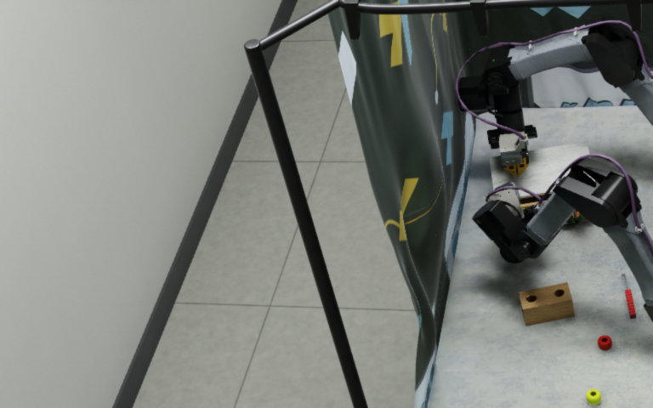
Q1. Could you tell me whether the wooden block near (544, 310) would fit into a gap 0.1 ft wide?
A1. No.

Q2. I'd like the distance from the camera to the wooden block near (544, 310). A rough figure will do.
A2. Approx. 11 ft.

